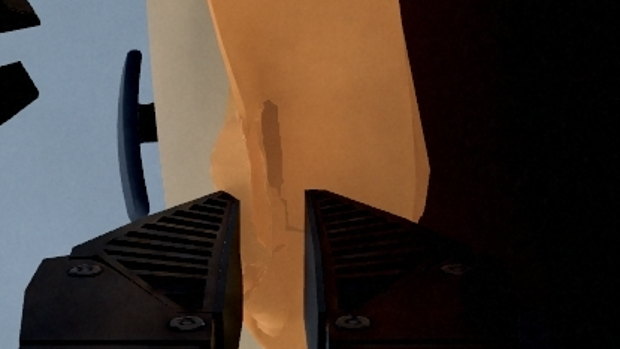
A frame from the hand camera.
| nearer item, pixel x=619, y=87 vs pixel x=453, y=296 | pixel x=453, y=296 |
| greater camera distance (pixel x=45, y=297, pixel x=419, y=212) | pixel x=419, y=212 |
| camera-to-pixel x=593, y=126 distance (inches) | 7.2 |
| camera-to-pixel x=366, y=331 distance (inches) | 5.0 |
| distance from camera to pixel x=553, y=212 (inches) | 7.9 |
